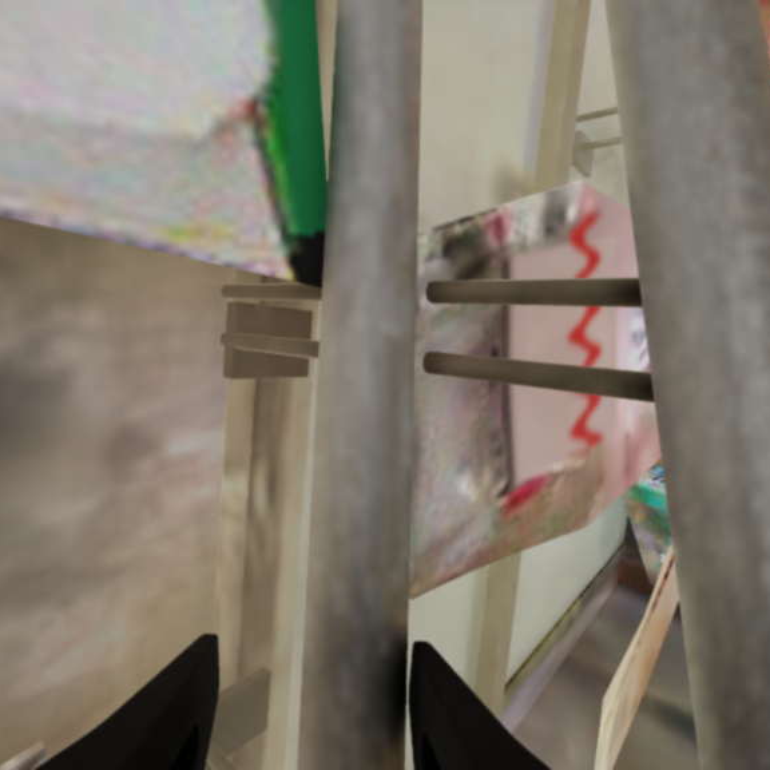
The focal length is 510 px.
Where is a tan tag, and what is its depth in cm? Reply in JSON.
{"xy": [649, 646], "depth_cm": 18.8}
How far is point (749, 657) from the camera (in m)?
0.055
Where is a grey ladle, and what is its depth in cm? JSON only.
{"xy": [342, 711], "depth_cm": 9.0}
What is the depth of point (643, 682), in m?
0.190
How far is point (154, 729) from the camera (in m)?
0.065
